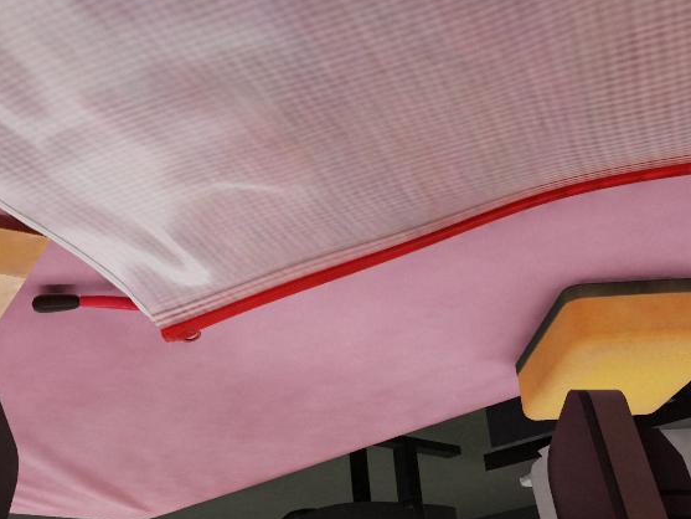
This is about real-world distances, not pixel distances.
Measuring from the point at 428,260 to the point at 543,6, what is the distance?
15.7 centimetres

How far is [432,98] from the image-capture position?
24.6cm

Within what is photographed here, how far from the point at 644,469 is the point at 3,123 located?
0.19m

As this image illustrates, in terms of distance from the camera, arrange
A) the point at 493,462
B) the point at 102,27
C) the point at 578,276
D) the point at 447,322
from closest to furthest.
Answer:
the point at 102,27 → the point at 578,276 → the point at 447,322 → the point at 493,462

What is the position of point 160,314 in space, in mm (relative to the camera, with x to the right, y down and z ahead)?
(-72, 22, 340)

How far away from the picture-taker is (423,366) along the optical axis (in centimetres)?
47.8

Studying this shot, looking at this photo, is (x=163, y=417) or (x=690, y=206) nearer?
(x=690, y=206)

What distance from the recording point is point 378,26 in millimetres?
216

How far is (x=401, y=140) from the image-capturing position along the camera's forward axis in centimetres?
26.5

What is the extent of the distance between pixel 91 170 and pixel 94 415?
10.96 inches

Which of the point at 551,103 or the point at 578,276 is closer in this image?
the point at 551,103

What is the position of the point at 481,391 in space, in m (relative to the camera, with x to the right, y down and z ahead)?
(0.081, 0.078, 0.526)

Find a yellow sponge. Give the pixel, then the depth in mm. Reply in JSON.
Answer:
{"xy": [588, 335], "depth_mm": 380}

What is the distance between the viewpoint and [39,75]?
22.8 cm

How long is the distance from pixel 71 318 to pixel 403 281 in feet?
0.48

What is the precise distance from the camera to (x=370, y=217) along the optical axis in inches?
11.86

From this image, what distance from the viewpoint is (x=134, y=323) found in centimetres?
39.4

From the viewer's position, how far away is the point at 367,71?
232 millimetres
